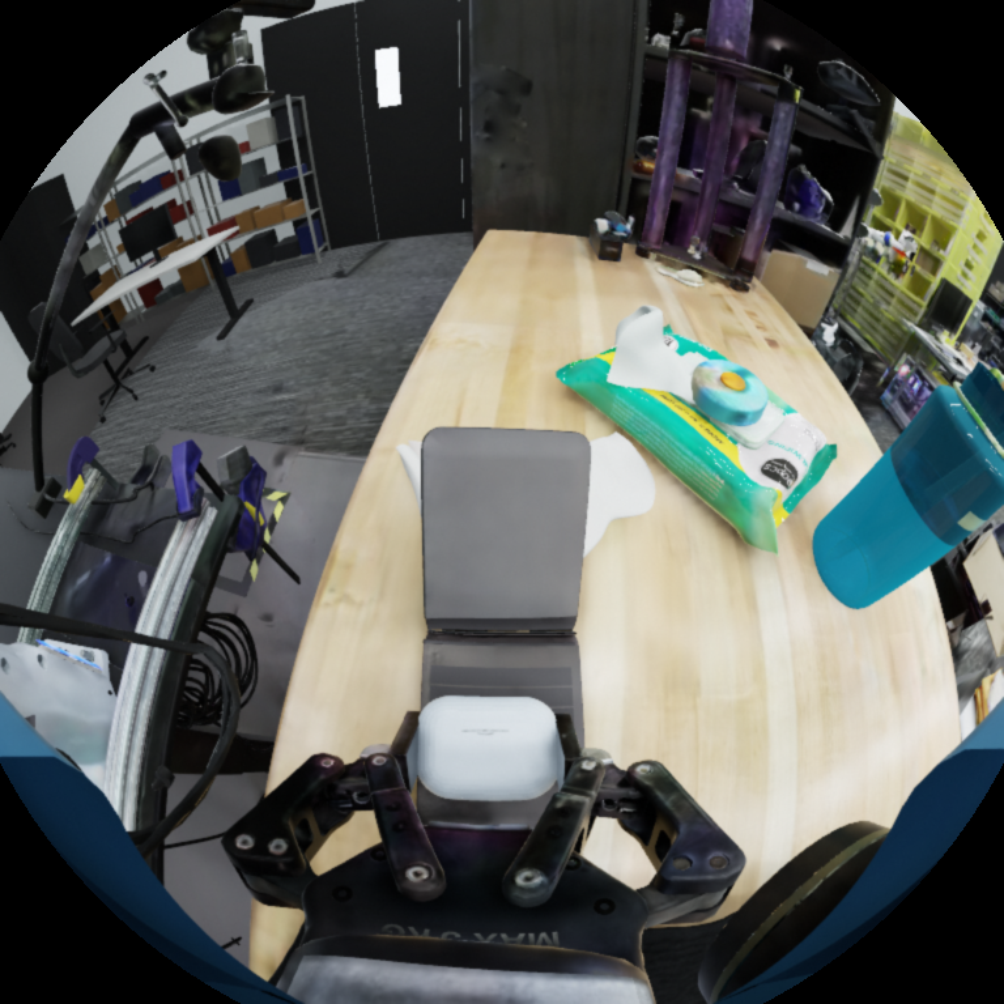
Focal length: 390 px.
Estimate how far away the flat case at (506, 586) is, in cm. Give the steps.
Physical size ~ 9.1 cm
Opposite edges: (423, 585), (580, 588)
Apparent size = sqrt((580 - 423)**2 + (588 - 585)**2) = 157 px
Depth = focal length * physical size / apparent size = 390 * 9.1 / 157 = 22.6 cm
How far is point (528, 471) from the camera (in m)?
0.21
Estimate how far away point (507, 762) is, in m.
0.13
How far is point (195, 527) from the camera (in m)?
0.29
